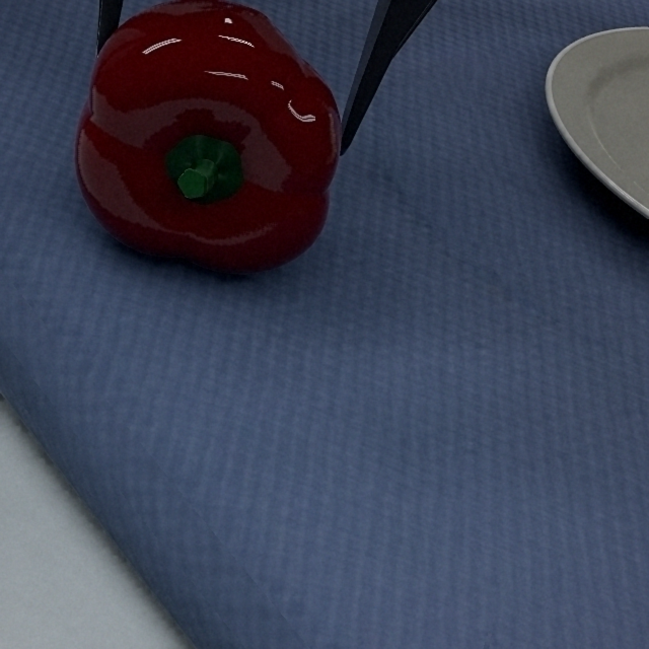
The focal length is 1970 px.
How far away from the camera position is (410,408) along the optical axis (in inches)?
21.77

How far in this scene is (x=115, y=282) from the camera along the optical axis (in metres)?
0.565

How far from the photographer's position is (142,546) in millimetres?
516

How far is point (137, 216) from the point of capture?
0.557 metres

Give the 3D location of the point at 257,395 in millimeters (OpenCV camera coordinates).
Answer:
(-18, 20, 538)

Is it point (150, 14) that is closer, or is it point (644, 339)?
point (150, 14)

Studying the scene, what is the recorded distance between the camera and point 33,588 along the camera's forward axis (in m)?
0.520

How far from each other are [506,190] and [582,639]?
220 mm

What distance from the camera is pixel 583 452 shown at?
1.832 feet

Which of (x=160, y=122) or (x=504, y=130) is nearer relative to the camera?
(x=160, y=122)

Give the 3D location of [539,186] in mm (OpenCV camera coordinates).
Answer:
(75, -48, 683)

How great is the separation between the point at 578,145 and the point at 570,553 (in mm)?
198

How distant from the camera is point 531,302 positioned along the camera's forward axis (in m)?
0.618

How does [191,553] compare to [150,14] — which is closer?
[191,553]

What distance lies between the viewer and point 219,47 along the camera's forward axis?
1.780 ft

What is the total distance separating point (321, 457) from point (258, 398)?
27 millimetres

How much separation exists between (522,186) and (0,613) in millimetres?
259
